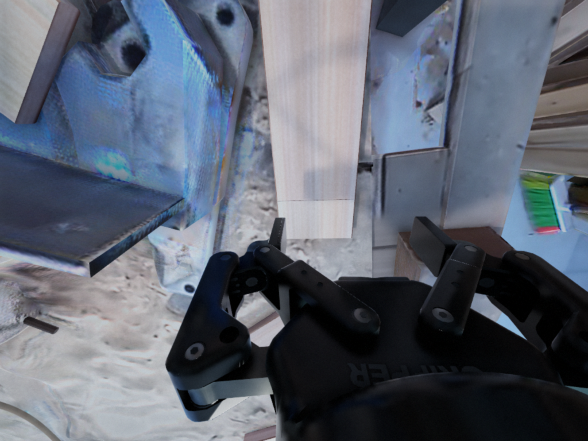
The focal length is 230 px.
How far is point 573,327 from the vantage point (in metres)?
0.07

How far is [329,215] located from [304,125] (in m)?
0.09

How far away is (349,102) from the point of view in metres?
0.18

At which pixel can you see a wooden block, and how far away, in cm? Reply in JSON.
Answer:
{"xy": [327, 31], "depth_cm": 16.0}

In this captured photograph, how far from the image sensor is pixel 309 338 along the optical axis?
72 millimetres

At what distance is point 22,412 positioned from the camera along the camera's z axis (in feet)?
1.15

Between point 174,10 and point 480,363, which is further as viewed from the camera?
point 174,10

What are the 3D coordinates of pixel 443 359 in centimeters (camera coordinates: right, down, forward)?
(4.2, 4.0, 6.5)

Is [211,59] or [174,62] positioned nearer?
[174,62]

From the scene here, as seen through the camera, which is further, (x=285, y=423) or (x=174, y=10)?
(x=174, y=10)

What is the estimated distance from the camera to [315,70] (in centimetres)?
17.1

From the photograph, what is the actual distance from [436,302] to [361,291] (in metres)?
0.03

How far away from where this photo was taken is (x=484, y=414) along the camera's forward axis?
3.2cm

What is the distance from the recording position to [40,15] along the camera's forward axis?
0.12 m

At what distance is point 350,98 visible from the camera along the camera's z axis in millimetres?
179

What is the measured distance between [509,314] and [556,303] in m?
0.03

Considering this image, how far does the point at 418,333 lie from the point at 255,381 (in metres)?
0.05

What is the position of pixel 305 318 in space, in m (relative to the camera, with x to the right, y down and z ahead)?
(0.004, 0.034, 0.079)
